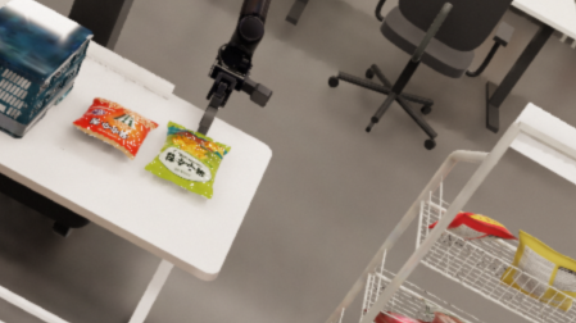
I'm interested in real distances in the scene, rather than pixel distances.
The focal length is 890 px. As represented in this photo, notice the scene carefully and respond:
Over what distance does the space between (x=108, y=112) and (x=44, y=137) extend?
0.17m

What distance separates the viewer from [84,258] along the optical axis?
2.87m

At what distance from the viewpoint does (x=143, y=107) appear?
2.30 metres

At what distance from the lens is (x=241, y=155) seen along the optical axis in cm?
233.4

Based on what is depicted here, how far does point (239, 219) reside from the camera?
6.938 ft

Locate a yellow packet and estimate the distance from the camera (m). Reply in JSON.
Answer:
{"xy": [539, 267], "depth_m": 1.944}

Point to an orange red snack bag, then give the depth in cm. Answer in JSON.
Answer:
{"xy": [112, 126], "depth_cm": 206.9}

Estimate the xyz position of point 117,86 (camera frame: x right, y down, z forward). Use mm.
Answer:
(-445, -196, 2321)

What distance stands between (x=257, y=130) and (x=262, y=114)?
14.8 cm

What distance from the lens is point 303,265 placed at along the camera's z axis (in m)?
3.36

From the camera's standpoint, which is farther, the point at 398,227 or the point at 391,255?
the point at 391,255

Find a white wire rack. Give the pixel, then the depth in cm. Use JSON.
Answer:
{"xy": [536, 142], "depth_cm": 180.4}

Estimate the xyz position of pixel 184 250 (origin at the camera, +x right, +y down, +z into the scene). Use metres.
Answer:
(-0.226, 0.194, 1.939)

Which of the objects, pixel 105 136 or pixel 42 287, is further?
pixel 42 287

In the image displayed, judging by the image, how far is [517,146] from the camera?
181.8 centimetres

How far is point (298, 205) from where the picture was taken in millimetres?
3657

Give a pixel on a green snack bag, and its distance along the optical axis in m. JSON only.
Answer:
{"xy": [185, 159], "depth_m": 2.121}

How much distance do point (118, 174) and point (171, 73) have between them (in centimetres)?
203.5

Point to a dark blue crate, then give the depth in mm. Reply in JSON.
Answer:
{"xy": [12, 28], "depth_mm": 1988}

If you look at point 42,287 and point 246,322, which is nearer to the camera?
point 42,287

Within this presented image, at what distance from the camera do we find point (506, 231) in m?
2.01

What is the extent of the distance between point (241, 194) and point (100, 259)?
892 millimetres
